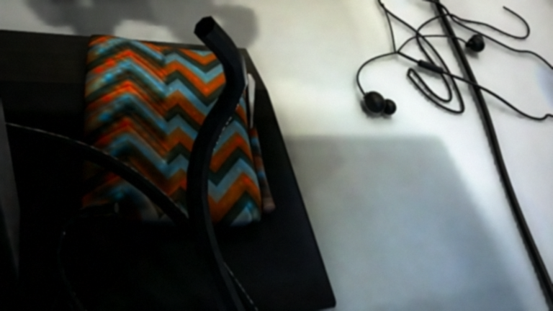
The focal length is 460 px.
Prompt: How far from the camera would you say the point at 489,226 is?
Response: 0.287 m

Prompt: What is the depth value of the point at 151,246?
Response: 0.187 m

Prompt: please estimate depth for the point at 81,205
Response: 0.186 m

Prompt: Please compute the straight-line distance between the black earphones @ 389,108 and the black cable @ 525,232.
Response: 0.115 m

